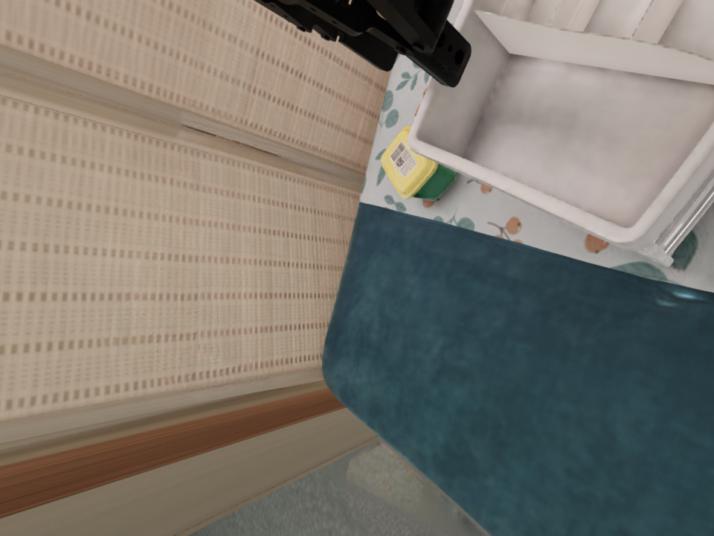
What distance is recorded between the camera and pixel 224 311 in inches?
26.80

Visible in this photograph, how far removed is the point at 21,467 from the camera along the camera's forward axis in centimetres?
51.6

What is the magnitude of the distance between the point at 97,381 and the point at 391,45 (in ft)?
2.004

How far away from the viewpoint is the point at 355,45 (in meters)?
0.204

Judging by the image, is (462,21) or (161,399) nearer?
(462,21)

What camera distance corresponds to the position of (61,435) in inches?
20.33

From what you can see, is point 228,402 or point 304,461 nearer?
point 228,402

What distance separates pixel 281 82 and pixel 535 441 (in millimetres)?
784

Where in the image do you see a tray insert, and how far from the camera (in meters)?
(564, 34), 0.184 meters

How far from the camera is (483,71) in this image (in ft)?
0.789

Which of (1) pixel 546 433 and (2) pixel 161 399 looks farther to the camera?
(2) pixel 161 399

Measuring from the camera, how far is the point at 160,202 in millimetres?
647

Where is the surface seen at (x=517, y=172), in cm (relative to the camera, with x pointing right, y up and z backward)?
(11.6, 6.8, -23.5)

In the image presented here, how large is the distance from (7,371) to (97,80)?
434 mm

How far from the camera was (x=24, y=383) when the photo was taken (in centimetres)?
51.1

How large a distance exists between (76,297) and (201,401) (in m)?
0.240

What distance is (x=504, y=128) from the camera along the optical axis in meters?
0.244

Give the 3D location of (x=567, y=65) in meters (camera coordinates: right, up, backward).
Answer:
(0.140, 0.133, -0.212)
